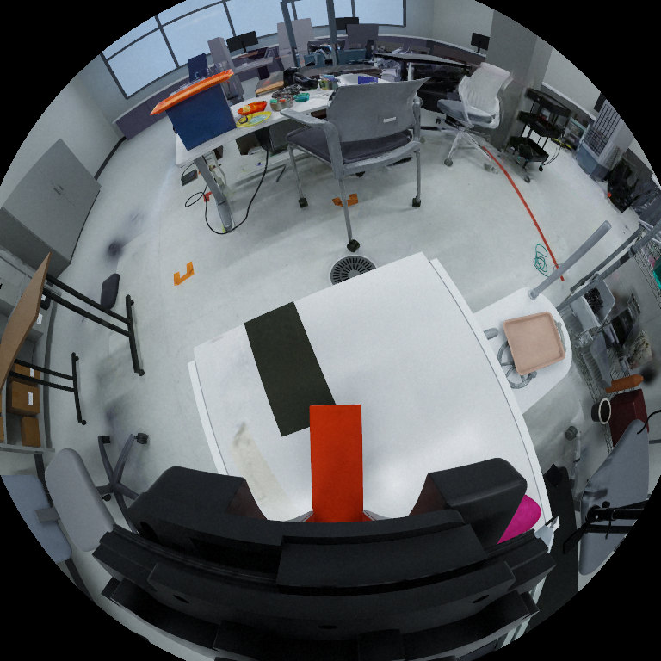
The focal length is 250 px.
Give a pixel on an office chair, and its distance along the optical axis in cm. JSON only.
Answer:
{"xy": [116, 486], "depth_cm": 75.1}

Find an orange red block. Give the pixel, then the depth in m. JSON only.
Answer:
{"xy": [328, 504], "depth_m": 0.117}

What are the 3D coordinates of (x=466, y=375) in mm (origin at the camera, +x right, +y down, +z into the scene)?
(109, 36, 177)

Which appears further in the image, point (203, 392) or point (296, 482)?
point (203, 392)

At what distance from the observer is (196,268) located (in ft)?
4.21

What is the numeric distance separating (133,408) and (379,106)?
5.948ft

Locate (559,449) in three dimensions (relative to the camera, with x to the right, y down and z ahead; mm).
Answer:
(1127, 588, 751)

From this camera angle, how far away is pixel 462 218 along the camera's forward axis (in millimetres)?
1219

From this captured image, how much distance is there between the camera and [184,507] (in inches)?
1.16

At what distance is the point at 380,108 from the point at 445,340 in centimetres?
89.7

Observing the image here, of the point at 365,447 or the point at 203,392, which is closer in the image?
the point at 365,447

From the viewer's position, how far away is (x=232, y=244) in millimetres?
1303

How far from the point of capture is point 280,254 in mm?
1238

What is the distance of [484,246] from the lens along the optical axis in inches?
44.99

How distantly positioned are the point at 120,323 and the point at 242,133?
4.470 feet

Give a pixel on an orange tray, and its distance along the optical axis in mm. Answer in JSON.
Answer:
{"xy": [200, 84], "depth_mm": 664}

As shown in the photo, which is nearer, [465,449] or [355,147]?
[465,449]

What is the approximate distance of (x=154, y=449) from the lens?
957mm

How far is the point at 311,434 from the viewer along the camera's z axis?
0.426ft

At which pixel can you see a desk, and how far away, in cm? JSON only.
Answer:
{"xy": [66, 288], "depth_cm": 68.7}

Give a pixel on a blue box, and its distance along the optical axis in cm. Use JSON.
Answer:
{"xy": [205, 119], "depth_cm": 71.3}

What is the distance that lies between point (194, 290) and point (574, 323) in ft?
6.47
